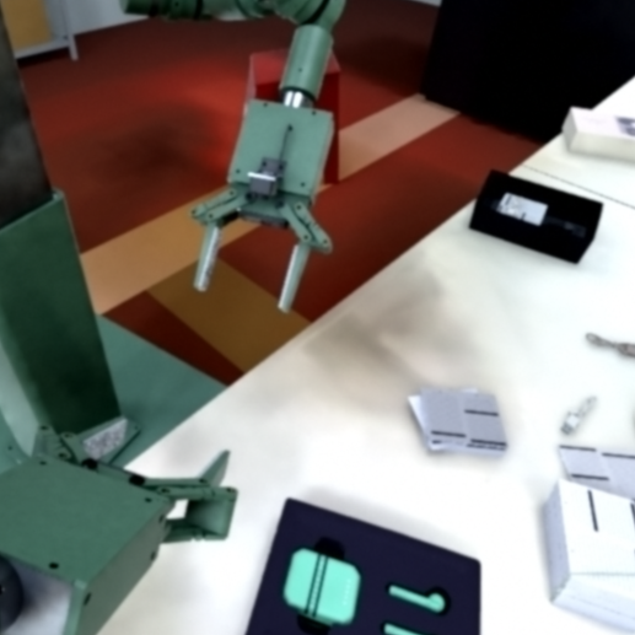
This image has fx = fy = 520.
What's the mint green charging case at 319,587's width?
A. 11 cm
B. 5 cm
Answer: B
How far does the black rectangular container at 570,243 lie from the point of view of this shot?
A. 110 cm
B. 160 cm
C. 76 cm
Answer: C
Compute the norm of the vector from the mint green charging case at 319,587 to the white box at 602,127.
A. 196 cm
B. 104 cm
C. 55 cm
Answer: B
